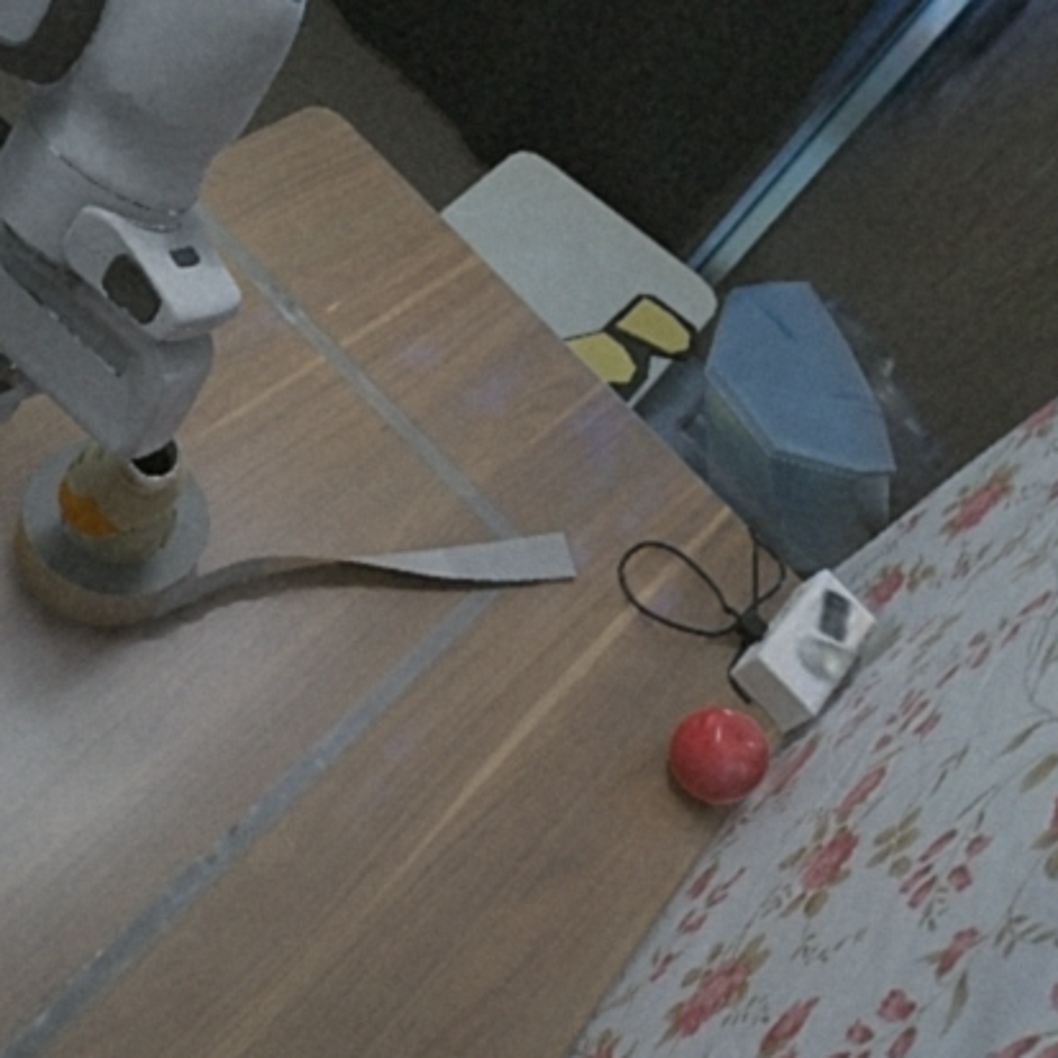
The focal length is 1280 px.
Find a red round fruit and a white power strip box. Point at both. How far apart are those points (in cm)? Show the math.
Red round fruit: pixel (723, 774), depth ≈ 99.8 cm
White power strip box: pixel (795, 636), depth ≈ 111.8 cm
Offset across the image ≈ 12.9 cm
Depth offset = 111.8 - 99.8 = 12.0 cm
Distance = √(offset across the image² + depth offset²) = √(12.9² + 12.0²) = 17.6 cm
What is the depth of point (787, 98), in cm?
218.5
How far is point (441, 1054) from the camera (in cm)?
86.3
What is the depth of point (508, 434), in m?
1.155
